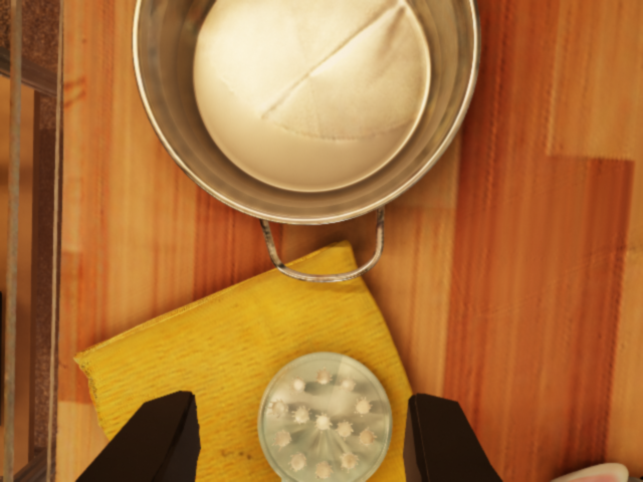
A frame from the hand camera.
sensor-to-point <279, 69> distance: 167 mm
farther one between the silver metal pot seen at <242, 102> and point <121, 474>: The silver metal pot seen at <242, 102>
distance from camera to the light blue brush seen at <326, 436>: 150 mm
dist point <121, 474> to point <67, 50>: 139 mm
